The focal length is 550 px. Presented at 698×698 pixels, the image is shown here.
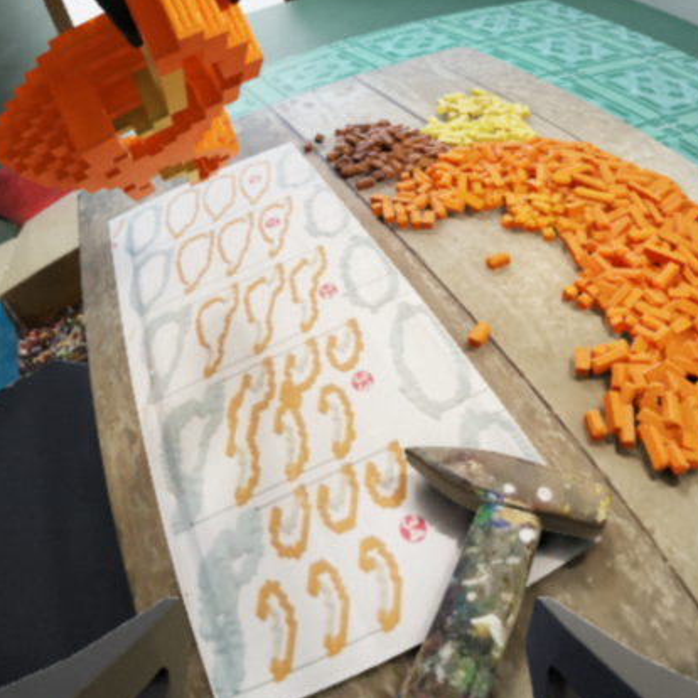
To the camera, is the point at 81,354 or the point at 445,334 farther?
the point at 81,354

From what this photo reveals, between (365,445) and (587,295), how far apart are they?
0.512 feet

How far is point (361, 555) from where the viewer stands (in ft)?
0.77

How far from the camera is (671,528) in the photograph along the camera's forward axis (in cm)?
21.0

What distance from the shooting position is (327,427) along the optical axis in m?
0.28

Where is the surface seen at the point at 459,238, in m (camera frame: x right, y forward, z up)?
(0.074, 0.365, 0.076)

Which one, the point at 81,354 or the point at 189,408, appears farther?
the point at 81,354

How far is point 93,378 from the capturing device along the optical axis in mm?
349

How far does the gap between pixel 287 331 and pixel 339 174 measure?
0.18 m

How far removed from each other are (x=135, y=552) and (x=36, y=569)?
180 millimetres

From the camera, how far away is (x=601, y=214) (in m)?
0.33

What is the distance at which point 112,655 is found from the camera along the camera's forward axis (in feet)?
0.23

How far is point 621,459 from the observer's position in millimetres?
238

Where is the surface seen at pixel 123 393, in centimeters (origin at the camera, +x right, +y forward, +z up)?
(-14.5, 33.3, -2.7)

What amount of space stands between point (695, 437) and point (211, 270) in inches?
13.00

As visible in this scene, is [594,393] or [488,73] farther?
[488,73]

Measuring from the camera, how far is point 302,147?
0.50 meters

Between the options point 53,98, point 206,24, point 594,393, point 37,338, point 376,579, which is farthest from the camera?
point 37,338

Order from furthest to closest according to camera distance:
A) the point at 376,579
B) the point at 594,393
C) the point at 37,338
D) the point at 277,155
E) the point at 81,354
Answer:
the point at 37,338, the point at 81,354, the point at 277,155, the point at 594,393, the point at 376,579

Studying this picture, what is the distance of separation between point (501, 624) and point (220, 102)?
22.5 centimetres

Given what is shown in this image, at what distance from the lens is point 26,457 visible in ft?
1.43

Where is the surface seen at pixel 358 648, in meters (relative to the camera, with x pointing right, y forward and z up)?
(0.003, 0.205, -0.124)
